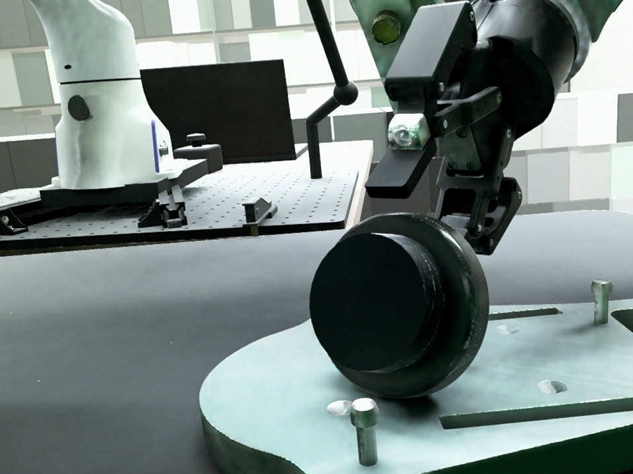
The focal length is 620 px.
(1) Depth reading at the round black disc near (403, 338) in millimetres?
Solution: 261 millimeters.
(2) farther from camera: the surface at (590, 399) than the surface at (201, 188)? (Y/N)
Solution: N.
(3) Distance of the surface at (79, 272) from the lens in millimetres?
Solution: 645 millimeters.
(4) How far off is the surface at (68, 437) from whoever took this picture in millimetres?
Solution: 330 millimeters.
